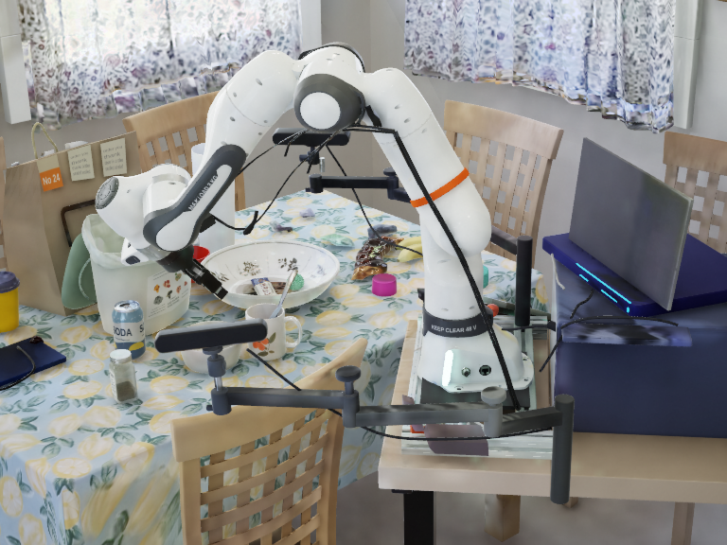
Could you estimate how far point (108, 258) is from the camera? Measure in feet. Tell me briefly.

From where the picture was taken, point (108, 258) is about 9.0 ft away.

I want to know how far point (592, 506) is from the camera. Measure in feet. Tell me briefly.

Measured from the camera, point (592, 506) is 11.6 ft away.

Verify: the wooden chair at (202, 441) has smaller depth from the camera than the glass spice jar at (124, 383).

Yes

